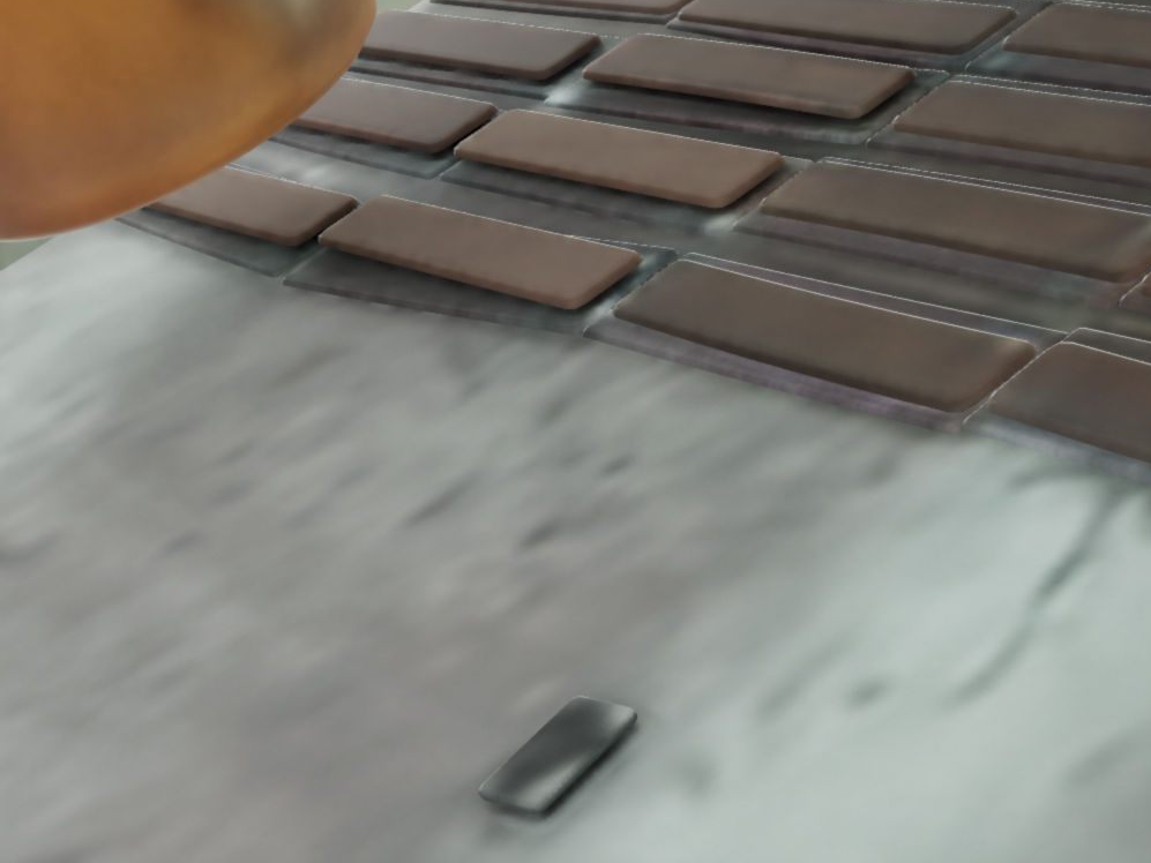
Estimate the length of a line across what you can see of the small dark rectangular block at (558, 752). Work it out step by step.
True size ~ 1.4 cm
Endpoints: (504, 806), (610, 702)
Size in pixels = sqrt((610 - 504)**2 + (806 - 702)**2) = 148 px
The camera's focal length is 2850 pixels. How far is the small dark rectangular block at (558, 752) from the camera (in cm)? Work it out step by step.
Distance = focal length * true size / size in pixels = 2850 * 1.4 / 148 = 27.0 cm
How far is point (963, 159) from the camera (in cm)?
34.7
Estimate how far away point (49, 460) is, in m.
0.372
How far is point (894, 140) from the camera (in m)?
0.358
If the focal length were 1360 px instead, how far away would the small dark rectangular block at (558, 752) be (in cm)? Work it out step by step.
Distance = focal length * true size / size in pixels = 1360 * 1.4 / 148 = 12.9 cm
